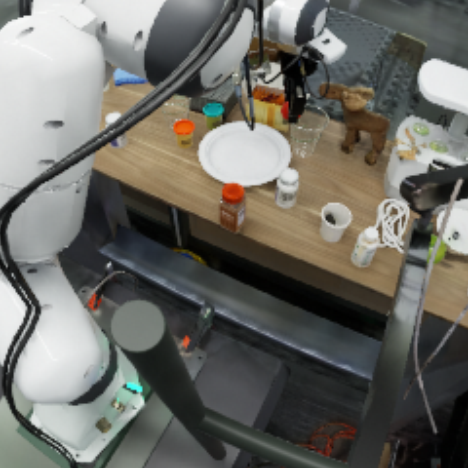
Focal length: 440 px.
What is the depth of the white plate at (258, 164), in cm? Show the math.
Real size: about 21.7 cm
Edge pixels: (198, 153), (290, 153)
Size in pixels = 290 - 198 = 92 px
Depth = focal length * real size / size in pixels = 440 * 21.7 / 92 = 103.8 cm
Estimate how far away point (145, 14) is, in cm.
26.6
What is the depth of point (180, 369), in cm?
23.5
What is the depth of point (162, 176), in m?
0.978
